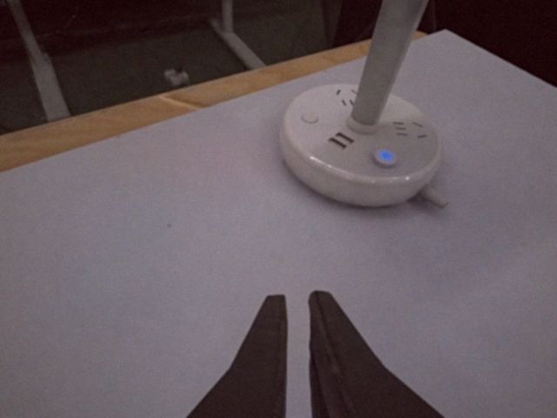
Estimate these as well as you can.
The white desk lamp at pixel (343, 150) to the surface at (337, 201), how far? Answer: Just about 3.5cm.
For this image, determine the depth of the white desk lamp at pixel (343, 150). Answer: Roughly 24.7cm from the viewpoint.
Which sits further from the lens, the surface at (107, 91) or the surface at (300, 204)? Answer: Farther: the surface at (107, 91)
